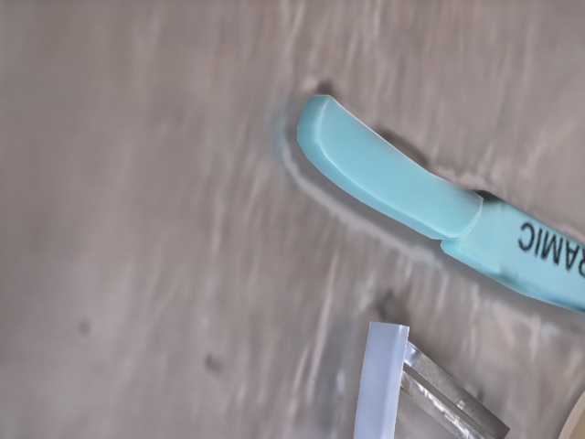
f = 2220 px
Going straight from the teal fruit knife @ <391, 169> to the spot at pixel <423, 194> covers 1.5 centimeters.
Seen from the camera, the teal fruit knife @ <391, 169> lies at a depth of 57.1 centimeters.
The depth at the spot at pixel <579, 257> is 63.5 centimeters.
The depth of the light blue peeler @ <379, 366> is 57.0 centimeters.
The spot at pixel <407, 207> sits 57.6 centimeters from the camera.
The spot at pixel <410, 367> has a depth from the camera of 57.9 centimeters.
By my estimate, the spot at pixel <366, 362> is 57.4 centimeters from the camera.
The camera sees the spot at pixel <546, 274> at a depth of 62.4 centimeters.
